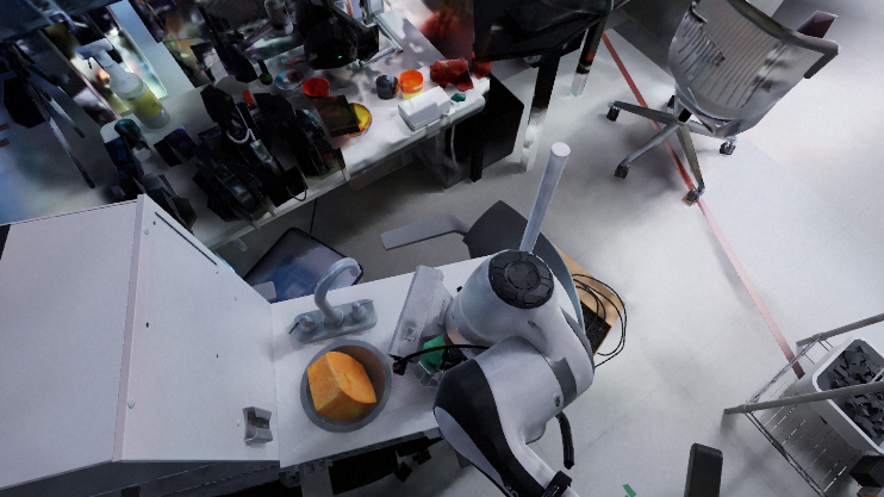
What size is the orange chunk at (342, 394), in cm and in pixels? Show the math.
Physical span ~ 12.8 cm
Edge pixels: (323, 355), (354, 418)
Span in pixels = sqrt((354 - 323)**2 + (418 - 355)**2) = 70 px
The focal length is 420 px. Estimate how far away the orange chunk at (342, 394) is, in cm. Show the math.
Depth = focal length * physical span / span in pixels = 420 * 12.8 / 70 = 76.8 cm
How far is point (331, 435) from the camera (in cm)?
72.9
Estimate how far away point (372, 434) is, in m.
0.731
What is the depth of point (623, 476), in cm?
150.9
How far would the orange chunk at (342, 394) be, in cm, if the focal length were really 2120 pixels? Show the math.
Depth = focal length * physical span / span in pixels = 2120 * 12.8 / 70 = 387.7 cm
